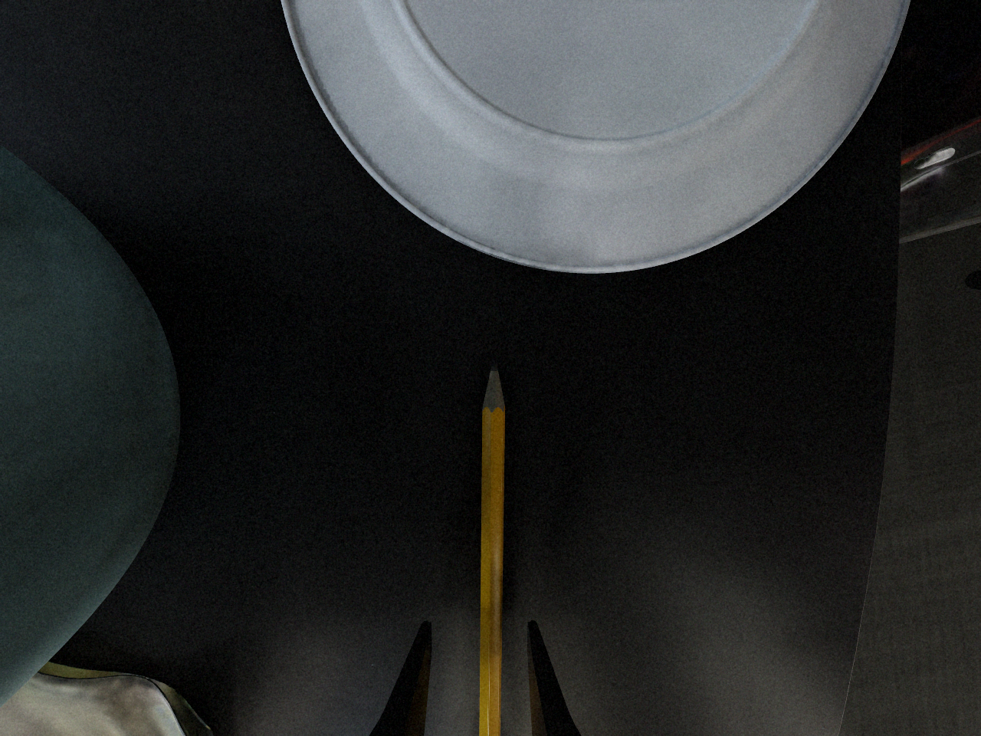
In this picture, the spot at 240,404 is left of the gripper or right?
1. right 2. left
2. left
tcp to the spot at 494,277 along the approach axis, how far
0.009 m
Would you say the spot at 8,141 is left or right of the gripper?
1. right 2. left
2. left
What's the tool-frame vertical offset between the gripper's line and the spot at 8,141?
1. up by 0.163 m 2. down by 0.163 m
1. up by 0.163 m
Determine the axial distance between the fingertips and the spot at 240,404.
0.008 m
Is the spot at 494,277 left or right of the gripper, and by how much?
right by 0.005 m
